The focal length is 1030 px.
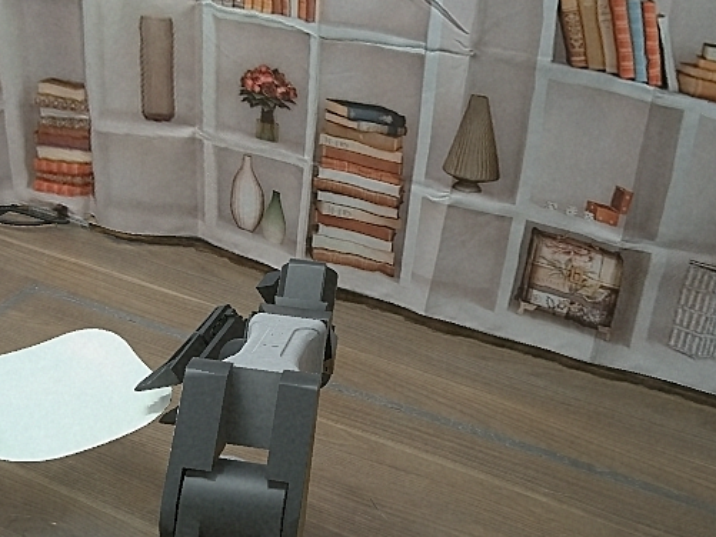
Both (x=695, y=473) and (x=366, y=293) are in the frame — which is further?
(x=366, y=293)

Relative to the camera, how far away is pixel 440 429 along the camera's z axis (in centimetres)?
134.4

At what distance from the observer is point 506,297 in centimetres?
149.4

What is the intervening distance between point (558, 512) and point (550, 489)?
0.132 feet

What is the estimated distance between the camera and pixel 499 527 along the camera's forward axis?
1.190 meters

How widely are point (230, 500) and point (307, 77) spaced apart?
3.027 ft

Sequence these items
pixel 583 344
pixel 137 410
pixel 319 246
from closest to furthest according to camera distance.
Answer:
1. pixel 137 410
2. pixel 583 344
3. pixel 319 246

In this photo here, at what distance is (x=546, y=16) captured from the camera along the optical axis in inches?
51.82

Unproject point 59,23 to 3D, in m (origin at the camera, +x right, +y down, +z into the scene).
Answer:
(-0.479, -0.393, 1.617)

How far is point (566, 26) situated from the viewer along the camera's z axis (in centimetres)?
131.4

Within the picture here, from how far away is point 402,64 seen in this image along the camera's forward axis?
1.410m

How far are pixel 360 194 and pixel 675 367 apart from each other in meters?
0.501

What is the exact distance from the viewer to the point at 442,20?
1365 mm

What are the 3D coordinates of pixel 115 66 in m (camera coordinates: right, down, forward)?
(-0.383, -0.319, 1.597)

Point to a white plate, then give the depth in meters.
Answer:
[63,406], 1.076 meters

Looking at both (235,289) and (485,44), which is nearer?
(485,44)

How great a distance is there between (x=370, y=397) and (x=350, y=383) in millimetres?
40

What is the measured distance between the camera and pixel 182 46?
61.35 inches
